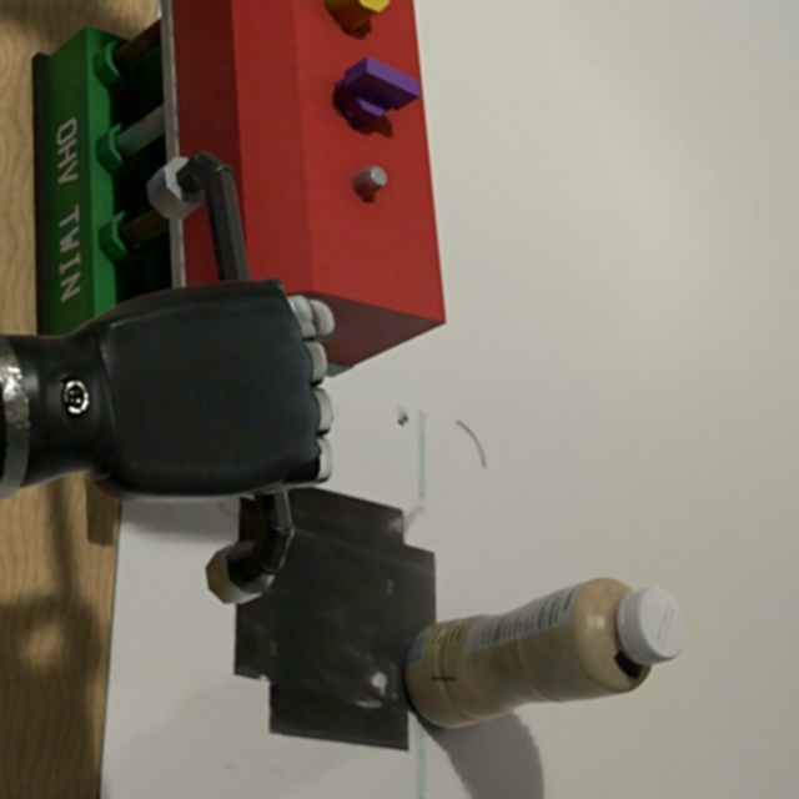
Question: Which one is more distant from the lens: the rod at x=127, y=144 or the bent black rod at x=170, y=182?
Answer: the rod

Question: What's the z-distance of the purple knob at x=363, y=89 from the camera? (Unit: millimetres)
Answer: 776 millimetres

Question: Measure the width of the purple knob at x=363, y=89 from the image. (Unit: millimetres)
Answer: 35 millimetres

